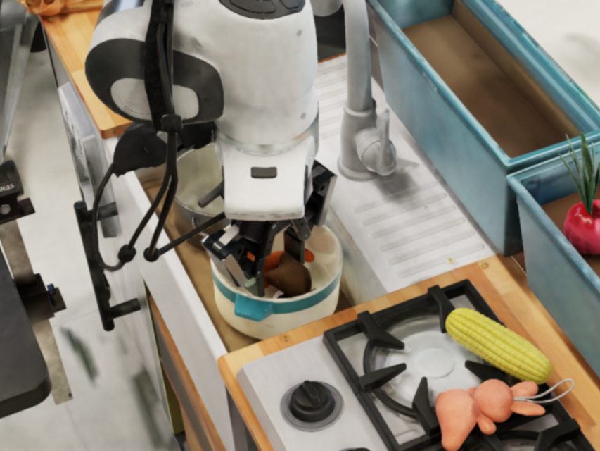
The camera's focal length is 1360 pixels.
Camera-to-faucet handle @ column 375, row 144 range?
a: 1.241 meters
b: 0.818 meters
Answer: a
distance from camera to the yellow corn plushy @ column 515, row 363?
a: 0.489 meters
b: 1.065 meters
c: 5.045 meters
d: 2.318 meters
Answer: b
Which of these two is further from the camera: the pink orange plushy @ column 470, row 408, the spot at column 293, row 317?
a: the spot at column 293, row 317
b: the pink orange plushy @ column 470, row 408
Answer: a
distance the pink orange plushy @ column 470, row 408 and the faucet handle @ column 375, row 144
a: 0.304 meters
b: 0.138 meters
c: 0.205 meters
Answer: a
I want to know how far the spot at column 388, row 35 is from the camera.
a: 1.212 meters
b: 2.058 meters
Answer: a
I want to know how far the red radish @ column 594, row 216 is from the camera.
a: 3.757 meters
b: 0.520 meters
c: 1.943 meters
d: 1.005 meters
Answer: d
